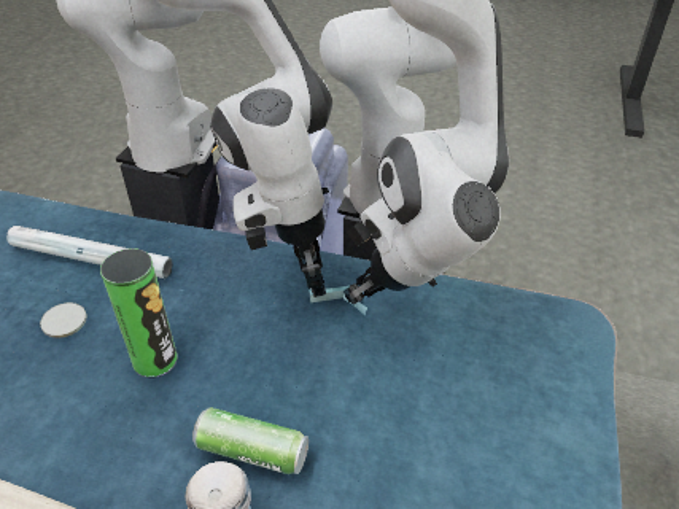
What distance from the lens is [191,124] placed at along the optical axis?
1369 millimetres

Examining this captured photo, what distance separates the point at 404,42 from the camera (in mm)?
1019

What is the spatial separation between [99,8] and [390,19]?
20.26 inches

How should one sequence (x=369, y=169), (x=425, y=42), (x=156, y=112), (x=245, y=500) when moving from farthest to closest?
1. (x=156, y=112)
2. (x=369, y=169)
3. (x=425, y=42)
4. (x=245, y=500)

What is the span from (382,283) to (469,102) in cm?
27.6

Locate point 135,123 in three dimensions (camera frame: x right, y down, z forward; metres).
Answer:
(-0.406, -0.262, 1.325)

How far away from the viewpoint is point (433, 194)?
31.01 inches

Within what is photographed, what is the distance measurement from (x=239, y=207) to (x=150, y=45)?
1.635 feet

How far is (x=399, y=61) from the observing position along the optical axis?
1033mm

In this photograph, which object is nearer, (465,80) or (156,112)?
(465,80)

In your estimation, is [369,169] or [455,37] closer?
[455,37]

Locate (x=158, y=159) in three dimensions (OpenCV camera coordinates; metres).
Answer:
(-0.372, -0.194, 1.361)

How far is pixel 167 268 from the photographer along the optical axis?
1155 mm

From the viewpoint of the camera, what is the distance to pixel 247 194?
0.96 m

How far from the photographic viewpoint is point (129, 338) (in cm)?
93.5

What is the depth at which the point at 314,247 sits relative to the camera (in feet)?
3.31

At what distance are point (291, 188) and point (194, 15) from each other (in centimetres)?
49.5
